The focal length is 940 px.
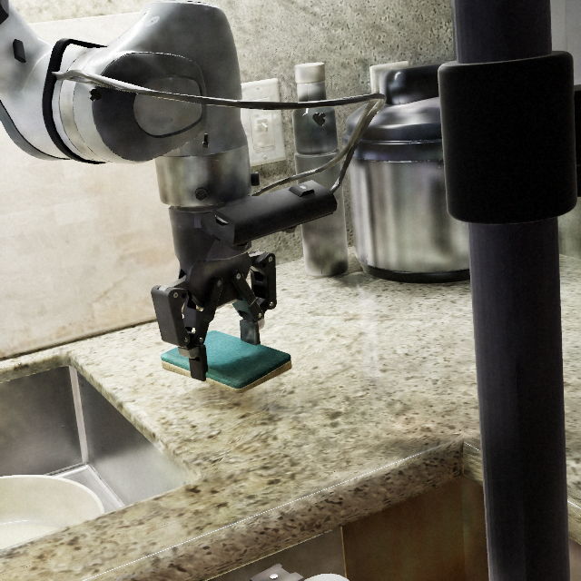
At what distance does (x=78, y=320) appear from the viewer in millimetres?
1156

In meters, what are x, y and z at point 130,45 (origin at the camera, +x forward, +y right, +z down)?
(0.772, -0.131, -0.200)

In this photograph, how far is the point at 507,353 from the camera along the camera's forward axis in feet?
1.198

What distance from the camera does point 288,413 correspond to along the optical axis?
907 mm

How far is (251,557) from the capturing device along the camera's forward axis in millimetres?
733

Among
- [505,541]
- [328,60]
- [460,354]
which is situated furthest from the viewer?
[328,60]

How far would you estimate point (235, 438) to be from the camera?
0.868 m

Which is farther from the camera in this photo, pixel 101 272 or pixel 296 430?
pixel 101 272

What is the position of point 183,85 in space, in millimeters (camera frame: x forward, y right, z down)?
(781, -88, -169)

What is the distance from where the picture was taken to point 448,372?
3.158ft

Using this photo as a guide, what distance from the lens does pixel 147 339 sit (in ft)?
3.741

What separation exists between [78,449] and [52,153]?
1.503 ft

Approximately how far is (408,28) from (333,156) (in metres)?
0.288

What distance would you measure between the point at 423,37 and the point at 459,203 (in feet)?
3.742

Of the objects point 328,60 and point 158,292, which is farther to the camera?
point 328,60

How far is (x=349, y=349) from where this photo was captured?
1.050 m

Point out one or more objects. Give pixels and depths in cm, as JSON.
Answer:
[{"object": "teal sponge", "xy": [225, 357], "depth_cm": 93.8}]

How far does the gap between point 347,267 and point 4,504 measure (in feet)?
1.796
